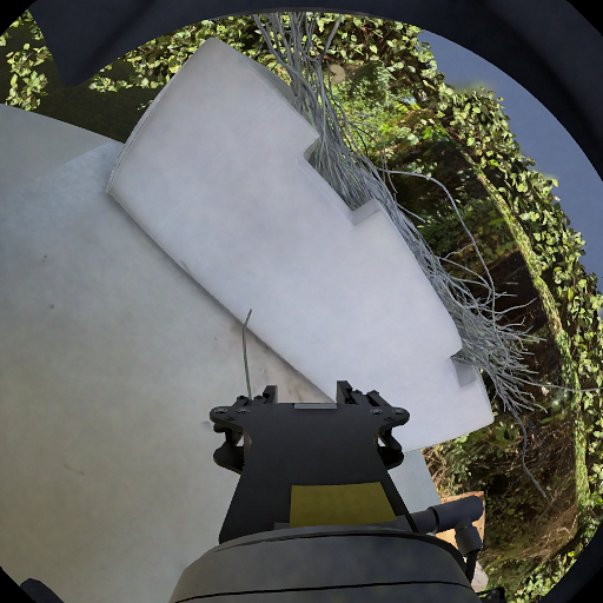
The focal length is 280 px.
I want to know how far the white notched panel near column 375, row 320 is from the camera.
294 mm

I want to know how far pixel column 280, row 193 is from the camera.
231 mm

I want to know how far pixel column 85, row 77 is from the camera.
8 mm

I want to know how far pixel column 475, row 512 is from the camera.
52 mm

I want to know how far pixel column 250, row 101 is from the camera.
188 mm

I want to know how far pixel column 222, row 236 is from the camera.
260 mm

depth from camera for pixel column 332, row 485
61 mm

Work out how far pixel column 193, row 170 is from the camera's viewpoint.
226 mm

